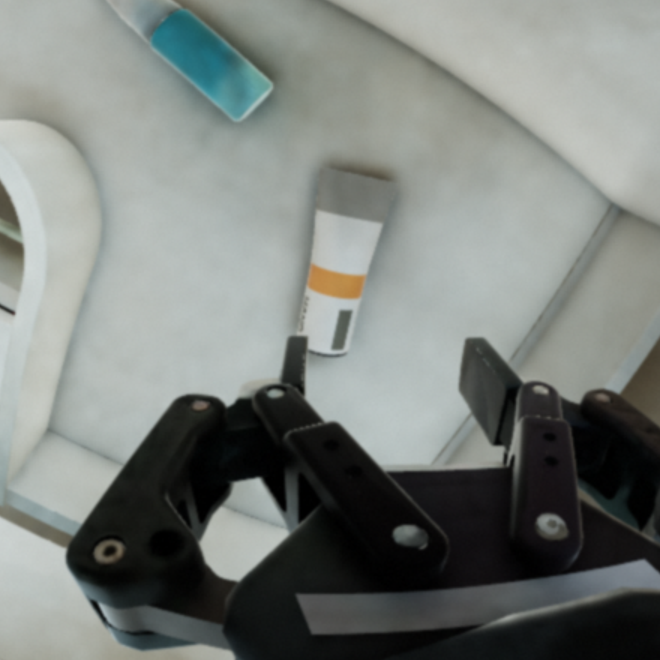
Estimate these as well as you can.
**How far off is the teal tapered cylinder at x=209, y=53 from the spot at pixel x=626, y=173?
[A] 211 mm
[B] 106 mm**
A

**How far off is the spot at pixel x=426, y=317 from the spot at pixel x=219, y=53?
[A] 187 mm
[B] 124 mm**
A

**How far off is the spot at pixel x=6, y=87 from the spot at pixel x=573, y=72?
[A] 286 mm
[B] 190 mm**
A

